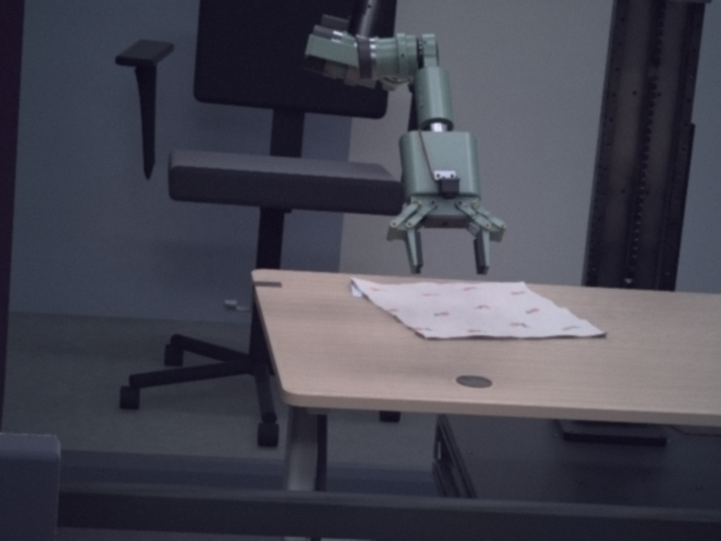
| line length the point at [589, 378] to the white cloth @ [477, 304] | 0.33 m |
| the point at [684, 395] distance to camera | 3.12 m |
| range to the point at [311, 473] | 3.22 m |
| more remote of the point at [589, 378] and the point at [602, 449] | the point at [602, 449] |
